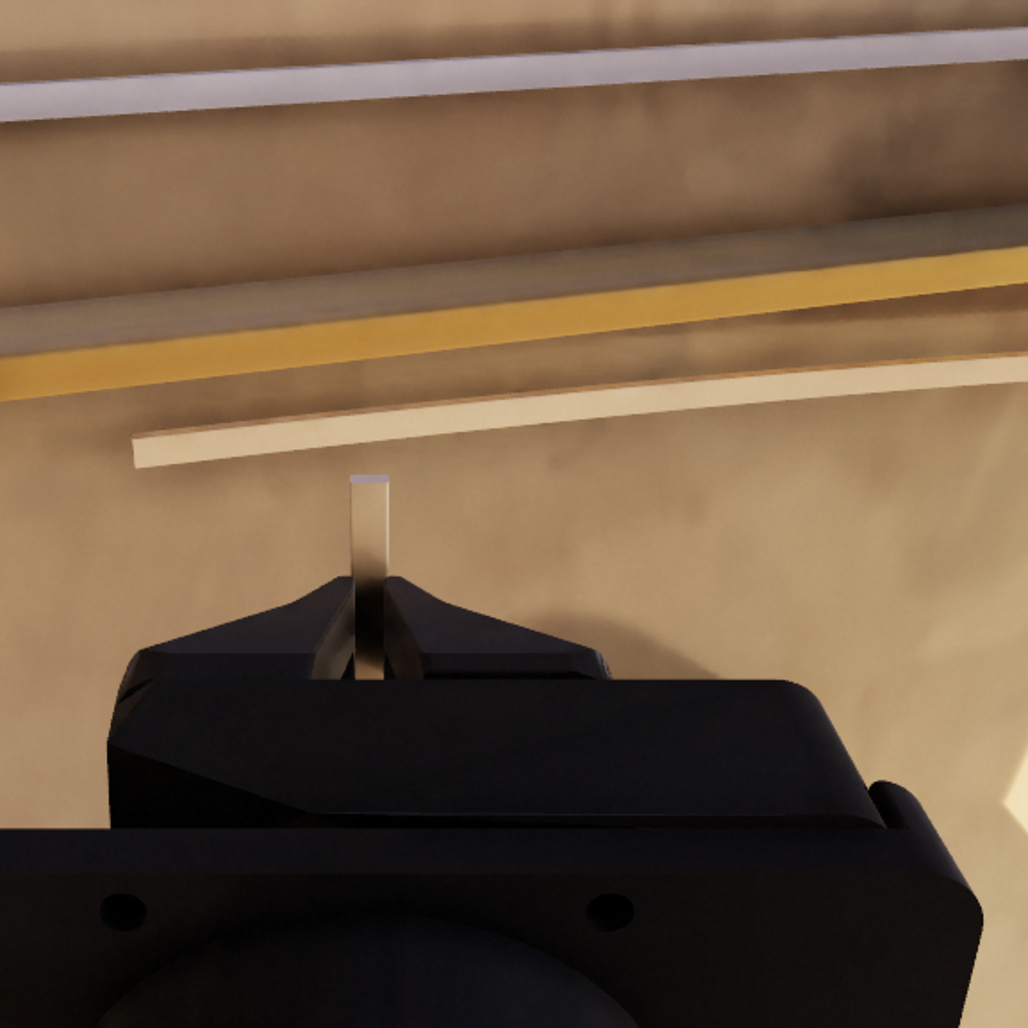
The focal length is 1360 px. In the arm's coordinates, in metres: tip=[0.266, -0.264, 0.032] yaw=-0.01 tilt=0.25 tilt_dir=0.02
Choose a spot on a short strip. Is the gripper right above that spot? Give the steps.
Short strip: at (165, 448)
Where the gripper would land: (303, 489)
Error right in the picture ≈ -0.026 m
Error up in the picture ≈ 0.013 m
Picture right, in the arm's axes = (cos(yaw), sin(yaw)) = (cos(-0.01), sin(-0.01)) = (1.000, -0.010)
Picture up, in the arm's axes = (-sin(yaw), cos(yaw)) = (0.010, 1.000)
Move = error right × picture right + error up × picture up = -0.026 × (1.000, -0.010) + 0.013 × (0.010, 1.000) = (-0.026, 0.013) m
Target = tip + move = (0.266, -0.264) + (-0.026, 0.013) = (0.240, -0.251) m
Distance to move = √((-0.026)² + 0.013²) = 0.029 m
Lined up (within 0.02 m)? 0.029 ≥ 0.02, so no
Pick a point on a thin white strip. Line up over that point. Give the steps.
Thin white strip: at (948, 49)
Where the gripper would land: (303, 489)
Error right in the picture ≈ 0.130 m
Error up in the picture ≈ 0.077 m
Picture right, in the arm's axes = (cos(yaw), sin(yaw)) = (cos(-0.01), sin(-0.01)) = (1.000, -0.010)
Picture up, in the arm's axes = (-sin(yaw), cos(yaw)) = (0.010, 1.000)
Move = error right × picture right + error up × picture up = 0.130 × (1.000, -0.010) + 0.077 × (0.010, 1.000) = (0.131, 0.076) m
Target = tip + move = (0.266, -0.264) + (0.131, 0.076) = (0.397, -0.188) m
Distance to move = √(0.131² + 0.076²) = 0.151 m
Lined up before moving (within 0.02 m)? 0.151 ≥ 0.02, so no
